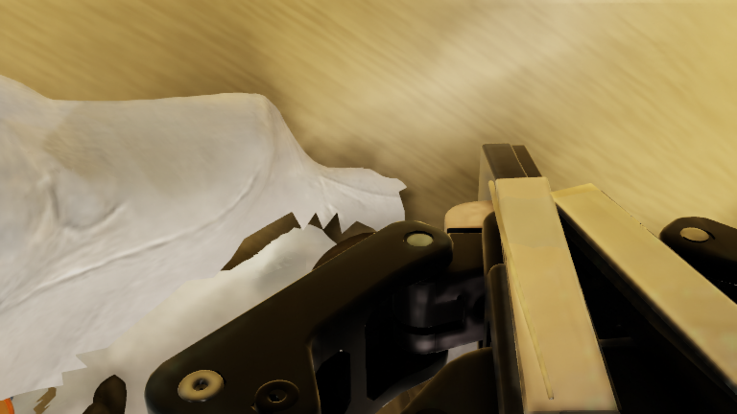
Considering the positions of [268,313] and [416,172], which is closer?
[268,313]

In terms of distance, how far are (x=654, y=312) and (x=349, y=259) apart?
4.7cm

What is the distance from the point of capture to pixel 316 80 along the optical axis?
22.1 cm

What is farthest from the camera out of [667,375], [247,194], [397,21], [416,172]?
[416,172]

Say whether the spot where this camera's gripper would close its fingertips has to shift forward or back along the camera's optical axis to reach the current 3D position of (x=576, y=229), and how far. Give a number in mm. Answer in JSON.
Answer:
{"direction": "back", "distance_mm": 62}

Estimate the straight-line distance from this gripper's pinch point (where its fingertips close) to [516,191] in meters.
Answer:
0.05

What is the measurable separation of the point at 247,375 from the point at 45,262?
7.7 cm

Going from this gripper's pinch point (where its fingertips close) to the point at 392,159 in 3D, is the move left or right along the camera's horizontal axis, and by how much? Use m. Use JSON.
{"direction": "left", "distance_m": 0.025}

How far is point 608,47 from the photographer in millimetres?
216

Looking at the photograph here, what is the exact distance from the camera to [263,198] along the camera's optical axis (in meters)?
0.19

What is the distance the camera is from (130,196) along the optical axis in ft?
0.52

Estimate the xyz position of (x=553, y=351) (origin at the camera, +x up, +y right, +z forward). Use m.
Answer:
(-0.017, 0.022, 0.082)

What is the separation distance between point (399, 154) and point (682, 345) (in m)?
0.15

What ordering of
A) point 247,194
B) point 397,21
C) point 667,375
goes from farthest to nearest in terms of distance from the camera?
point 397,21 → point 247,194 → point 667,375

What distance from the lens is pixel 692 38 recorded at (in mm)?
215

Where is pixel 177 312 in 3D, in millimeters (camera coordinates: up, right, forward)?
(-40, -73, 264)

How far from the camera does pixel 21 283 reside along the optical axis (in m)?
0.14

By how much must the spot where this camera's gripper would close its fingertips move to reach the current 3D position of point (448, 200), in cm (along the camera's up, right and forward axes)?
(-0.4, -0.5, 7.2)

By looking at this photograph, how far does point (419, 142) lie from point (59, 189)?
0.12 m

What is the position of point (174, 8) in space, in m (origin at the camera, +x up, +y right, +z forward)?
(0.060, -0.058, 0.209)

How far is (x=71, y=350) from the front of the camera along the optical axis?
0.670 ft

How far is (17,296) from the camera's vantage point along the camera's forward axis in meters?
0.15

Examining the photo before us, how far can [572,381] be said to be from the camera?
0.08 metres

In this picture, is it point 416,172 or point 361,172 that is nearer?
point 361,172

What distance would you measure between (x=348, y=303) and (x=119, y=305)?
0.12m

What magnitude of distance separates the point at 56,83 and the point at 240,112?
3.15 inches
